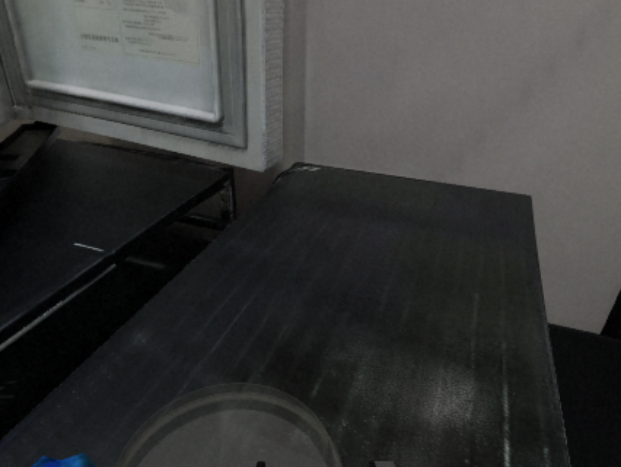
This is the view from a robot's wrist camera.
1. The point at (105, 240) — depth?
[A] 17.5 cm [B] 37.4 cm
[B] 37.4 cm
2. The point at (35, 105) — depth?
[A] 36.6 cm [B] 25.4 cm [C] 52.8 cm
[C] 52.8 cm
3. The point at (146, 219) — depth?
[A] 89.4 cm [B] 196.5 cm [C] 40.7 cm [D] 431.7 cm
[C] 40.7 cm
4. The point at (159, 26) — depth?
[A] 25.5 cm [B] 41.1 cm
[B] 41.1 cm
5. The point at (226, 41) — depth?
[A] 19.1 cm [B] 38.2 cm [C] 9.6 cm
[B] 38.2 cm
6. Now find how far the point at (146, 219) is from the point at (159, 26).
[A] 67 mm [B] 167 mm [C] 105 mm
[B] 167 mm
